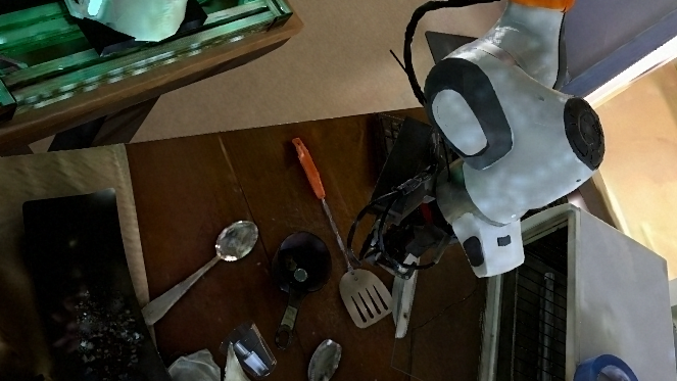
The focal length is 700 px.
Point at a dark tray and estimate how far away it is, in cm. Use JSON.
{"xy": [93, 328], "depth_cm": 78.7}
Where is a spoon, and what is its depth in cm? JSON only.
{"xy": [236, 233], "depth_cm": 94.6}
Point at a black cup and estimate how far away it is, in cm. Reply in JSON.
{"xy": [311, 253], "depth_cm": 99.3}
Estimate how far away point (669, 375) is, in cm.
103.1
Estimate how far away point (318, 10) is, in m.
2.35
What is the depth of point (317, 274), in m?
0.98
